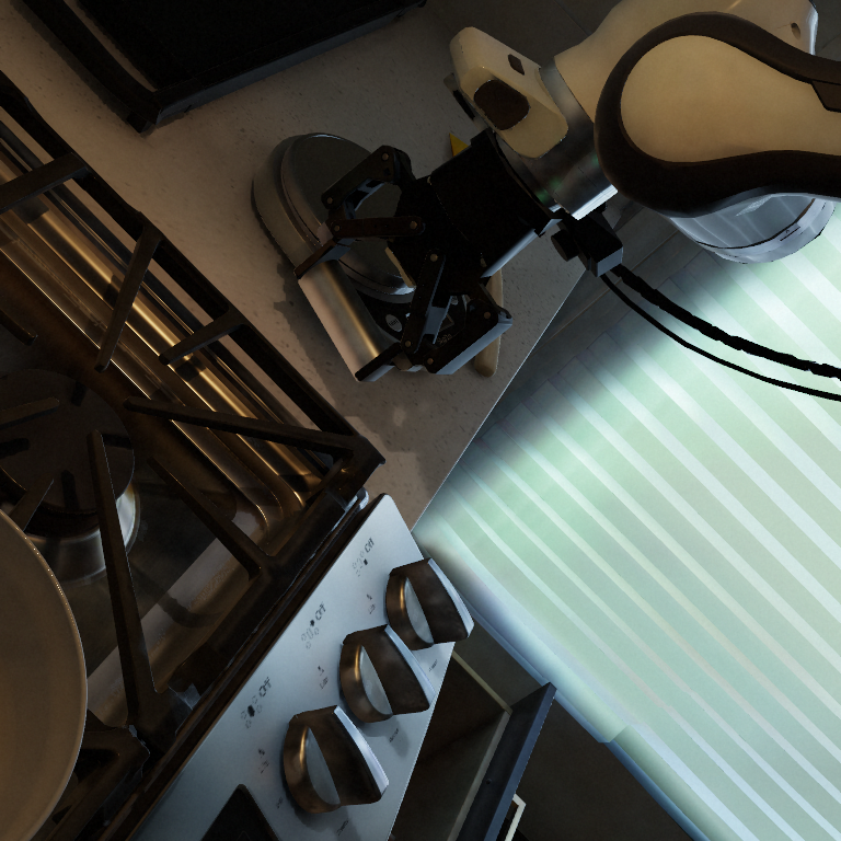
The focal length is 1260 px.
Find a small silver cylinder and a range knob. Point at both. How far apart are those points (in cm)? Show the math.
Small silver cylinder: at (366, 341), depth ~ 82.6 cm
Range knob: at (439, 614), depth ~ 75.0 cm
Difference in the image plane ~ 17.4 cm
Depth difference = 82.6 - 75.0 = 7.6 cm
Total distance = sqrt(difference in the image plane**2 + depth difference**2) = sqrt(17.4**2 + 7.6**2) = 19.0 cm
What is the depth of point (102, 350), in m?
0.678
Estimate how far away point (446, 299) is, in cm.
82.0
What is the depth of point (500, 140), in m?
0.761
